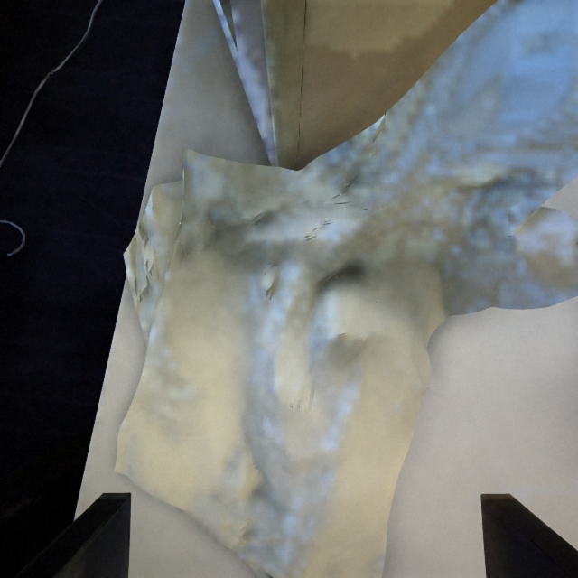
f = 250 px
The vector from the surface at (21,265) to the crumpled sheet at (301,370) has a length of 1251 millimeters.
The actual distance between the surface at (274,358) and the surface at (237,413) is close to 42 millimeters.
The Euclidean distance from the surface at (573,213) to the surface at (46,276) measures 1259 millimeters.
